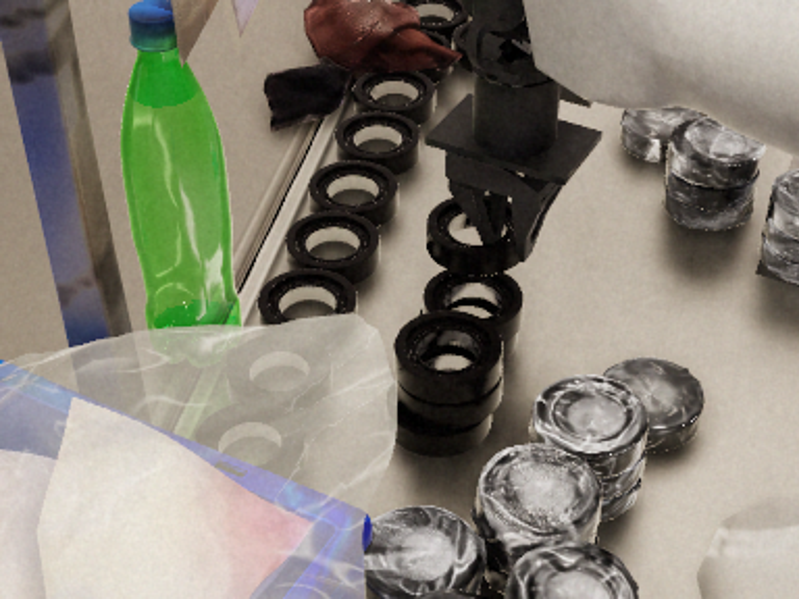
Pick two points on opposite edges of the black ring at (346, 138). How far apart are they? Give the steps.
Actual size ~ 7.1 cm
Edges: (335, 144), (419, 144)
Size in pixels = 419 - 335 = 84 px
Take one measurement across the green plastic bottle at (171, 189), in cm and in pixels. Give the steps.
Actual size ~ 6.6 cm
Edges: (125, 195), (228, 183)
Size in pixels = sqrt((228 - 125)**2 + (195 - 183)**2) = 104 px
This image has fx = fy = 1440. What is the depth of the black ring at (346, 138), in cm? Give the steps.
Depth = focal length * actual size / size in pixels = 1440 * 7.1 / 84 = 121.7 cm
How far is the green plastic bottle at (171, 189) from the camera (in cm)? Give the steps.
Depth = focal length * actual size / size in pixels = 1440 * 6.6 / 104 = 91.4 cm
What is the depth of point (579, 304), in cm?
110.2
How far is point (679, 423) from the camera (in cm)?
97.7
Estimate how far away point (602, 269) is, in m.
1.137
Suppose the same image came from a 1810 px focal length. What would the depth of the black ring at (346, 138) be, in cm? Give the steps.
Depth = focal length * actual size / size in pixels = 1810 * 7.1 / 84 = 153.0 cm
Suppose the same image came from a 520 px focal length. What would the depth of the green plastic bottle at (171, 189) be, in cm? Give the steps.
Depth = focal length * actual size / size in pixels = 520 * 6.6 / 104 = 33.0 cm
